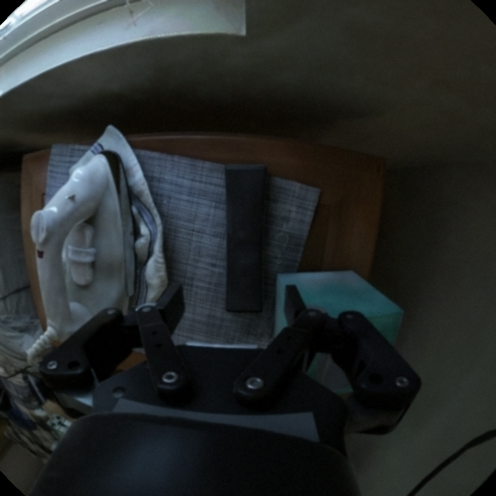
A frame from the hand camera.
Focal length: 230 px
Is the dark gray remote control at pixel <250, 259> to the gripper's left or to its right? right
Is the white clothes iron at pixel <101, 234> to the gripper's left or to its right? left
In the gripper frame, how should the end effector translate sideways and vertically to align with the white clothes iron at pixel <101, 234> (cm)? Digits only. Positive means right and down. (-17.1, -2.9)
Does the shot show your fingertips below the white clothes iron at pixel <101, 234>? yes
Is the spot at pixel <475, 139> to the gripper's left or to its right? right
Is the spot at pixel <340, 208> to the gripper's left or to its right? right
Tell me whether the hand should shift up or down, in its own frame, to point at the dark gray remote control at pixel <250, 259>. down
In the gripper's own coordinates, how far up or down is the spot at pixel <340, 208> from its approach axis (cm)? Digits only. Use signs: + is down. -5.4
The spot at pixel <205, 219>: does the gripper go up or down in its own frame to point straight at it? up
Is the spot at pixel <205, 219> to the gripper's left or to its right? left
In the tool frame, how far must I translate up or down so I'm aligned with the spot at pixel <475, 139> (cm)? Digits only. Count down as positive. -19.3
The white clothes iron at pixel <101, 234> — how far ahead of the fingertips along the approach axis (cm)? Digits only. 9.2
